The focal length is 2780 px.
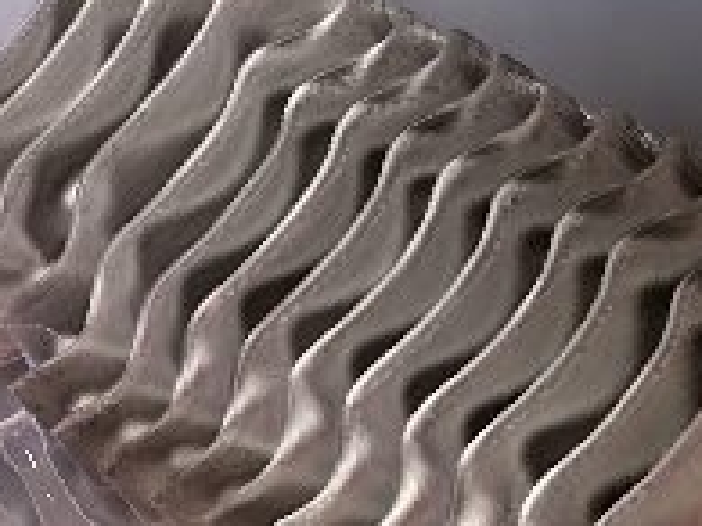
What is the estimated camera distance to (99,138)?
0.538 m

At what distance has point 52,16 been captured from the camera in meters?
0.556

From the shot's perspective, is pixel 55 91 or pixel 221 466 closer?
pixel 221 466

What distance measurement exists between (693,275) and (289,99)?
91 millimetres

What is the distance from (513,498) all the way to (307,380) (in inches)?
1.70

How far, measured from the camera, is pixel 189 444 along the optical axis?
491 millimetres

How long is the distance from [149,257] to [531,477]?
89 millimetres

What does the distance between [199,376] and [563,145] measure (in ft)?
0.258

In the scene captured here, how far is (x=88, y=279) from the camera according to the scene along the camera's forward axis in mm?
518

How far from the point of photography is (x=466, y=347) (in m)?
0.488

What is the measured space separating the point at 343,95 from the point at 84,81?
2.20 inches

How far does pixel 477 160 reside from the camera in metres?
0.506

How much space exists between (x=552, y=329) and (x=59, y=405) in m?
0.092

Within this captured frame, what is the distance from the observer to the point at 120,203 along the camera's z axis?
0.529 m

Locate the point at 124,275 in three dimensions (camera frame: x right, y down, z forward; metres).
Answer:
(-0.042, 0.002, 0.514)

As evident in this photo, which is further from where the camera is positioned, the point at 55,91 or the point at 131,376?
the point at 55,91

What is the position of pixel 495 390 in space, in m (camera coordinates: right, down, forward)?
(0.025, 0.022, 0.479)

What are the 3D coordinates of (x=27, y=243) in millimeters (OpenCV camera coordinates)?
(-61, -4, 527)

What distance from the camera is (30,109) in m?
0.543

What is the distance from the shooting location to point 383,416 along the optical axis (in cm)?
48.3
